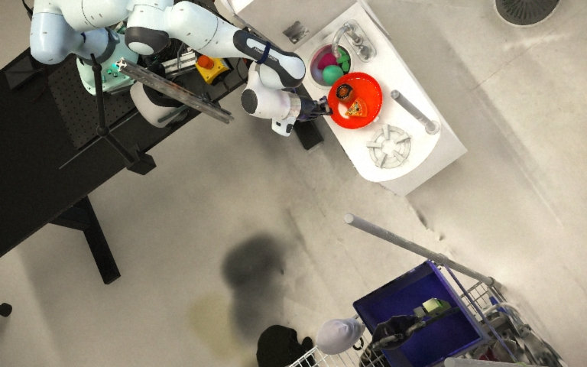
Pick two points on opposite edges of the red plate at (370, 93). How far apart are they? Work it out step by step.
Physical size: about 18.1 cm
Edges: (350, 72), (359, 128)
Size in pixels = sqrt((359 - 350)^2 + (128 - 72)^2) = 57 px
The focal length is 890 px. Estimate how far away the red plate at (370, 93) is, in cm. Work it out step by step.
Depth = focal length * physical size / size in pixels = 890 * 18.1 / 57 = 282.6 cm
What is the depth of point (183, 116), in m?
2.751
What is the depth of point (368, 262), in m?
3.170
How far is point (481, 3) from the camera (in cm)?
318.1
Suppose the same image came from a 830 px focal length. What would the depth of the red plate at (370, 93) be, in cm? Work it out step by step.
Depth = focal length * physical size / size in pixels = 830 * 18.1 / 57 = 263.6 cm
